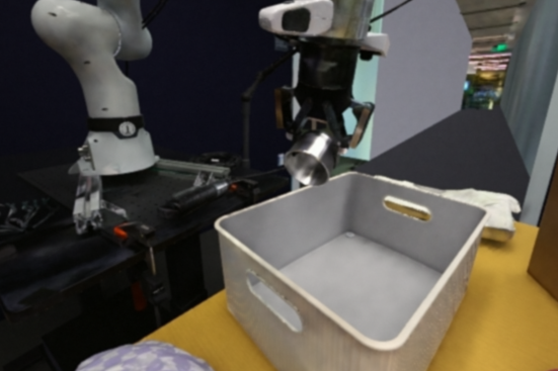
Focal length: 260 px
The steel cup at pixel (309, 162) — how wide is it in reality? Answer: Approx. 6.8 cm
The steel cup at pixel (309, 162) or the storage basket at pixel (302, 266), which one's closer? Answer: The steel cup
